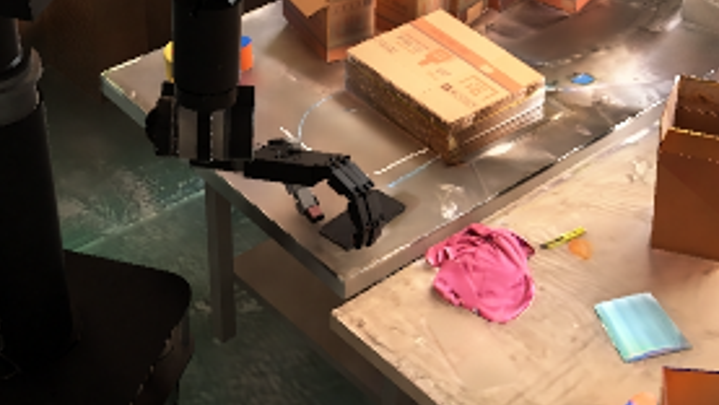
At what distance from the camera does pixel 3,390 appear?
Around 2.96 m
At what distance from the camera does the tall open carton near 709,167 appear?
Around 2.64 m
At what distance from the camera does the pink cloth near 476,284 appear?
Around 2.68 m
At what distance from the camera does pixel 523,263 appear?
Around 2.74 m
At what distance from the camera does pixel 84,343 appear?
Around 3.06 m
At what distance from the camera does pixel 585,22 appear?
Around 3.32 m
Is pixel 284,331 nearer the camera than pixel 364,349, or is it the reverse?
Pixel 364,349
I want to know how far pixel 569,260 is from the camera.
Around 2.76 m
